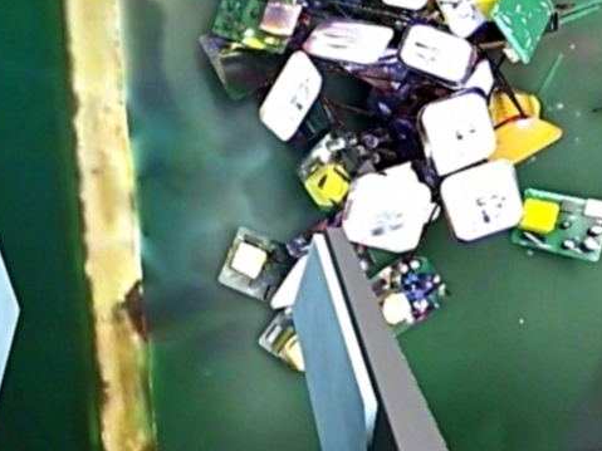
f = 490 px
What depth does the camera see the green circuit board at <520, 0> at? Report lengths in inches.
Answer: 12
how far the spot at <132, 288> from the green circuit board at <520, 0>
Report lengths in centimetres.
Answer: 28
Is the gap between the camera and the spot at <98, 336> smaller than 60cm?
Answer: Yes
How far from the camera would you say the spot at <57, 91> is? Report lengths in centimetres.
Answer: 31
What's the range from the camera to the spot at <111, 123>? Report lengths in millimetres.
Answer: 314
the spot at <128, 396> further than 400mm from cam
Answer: No
